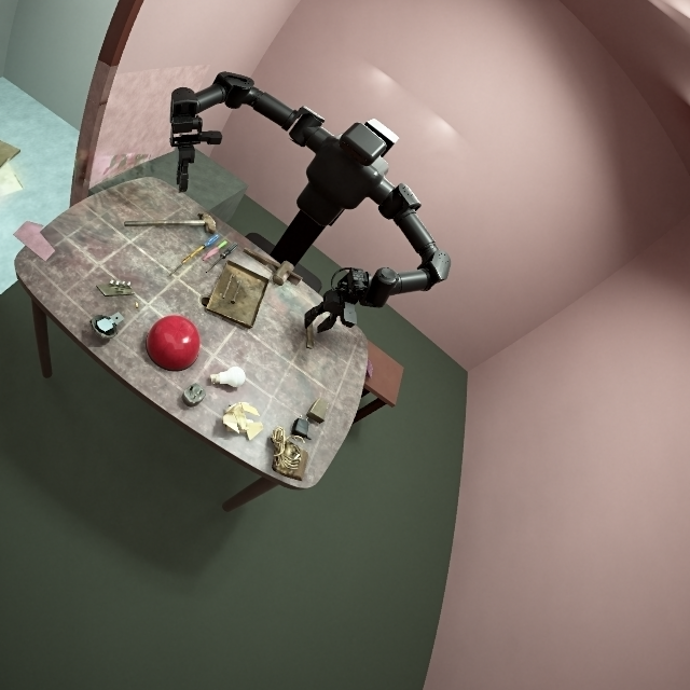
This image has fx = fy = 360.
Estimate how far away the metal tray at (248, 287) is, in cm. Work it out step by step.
True size ≈ 16.7 cm
Edges: (216, 284), (260, 304)
Size in the image = √((260 − 216)² + (304 − 284)²) = 48 px
Distance = focal length × true size ÷ size in the image = 360 × 16.7 ÷ 48 = 125.2 cm
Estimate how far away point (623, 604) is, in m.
0.93
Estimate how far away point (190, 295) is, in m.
1.04
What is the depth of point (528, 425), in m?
2.24
